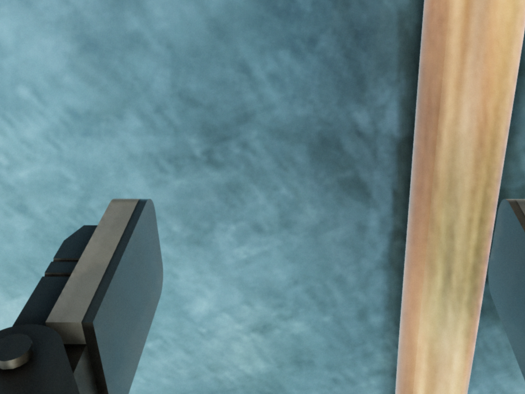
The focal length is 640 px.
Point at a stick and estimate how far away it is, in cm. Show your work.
Location: (472, 130)
Edge pixels: (410, 190), (498, 197)
Apparent size = √((498 − 410)² + (197 − 190)²) = 88 px
True size ≈ 2.4 cm
Depth = focal length × true size ÷ apparent size = 640 × 2.4 ÷ 88 = 17.5 cm
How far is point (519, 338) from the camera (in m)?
0.112
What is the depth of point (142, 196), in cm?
20.0
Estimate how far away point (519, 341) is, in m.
0.112
